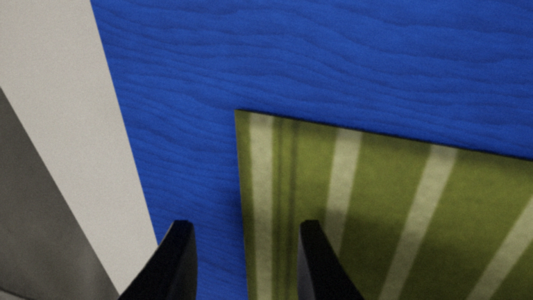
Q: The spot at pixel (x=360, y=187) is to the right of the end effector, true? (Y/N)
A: Y
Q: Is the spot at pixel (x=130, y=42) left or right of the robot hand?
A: Left
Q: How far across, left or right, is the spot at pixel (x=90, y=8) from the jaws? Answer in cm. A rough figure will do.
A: 8 centimetres left
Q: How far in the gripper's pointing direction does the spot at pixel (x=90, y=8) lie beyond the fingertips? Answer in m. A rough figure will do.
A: 0.12 metres
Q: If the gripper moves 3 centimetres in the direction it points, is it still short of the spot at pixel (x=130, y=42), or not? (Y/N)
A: N
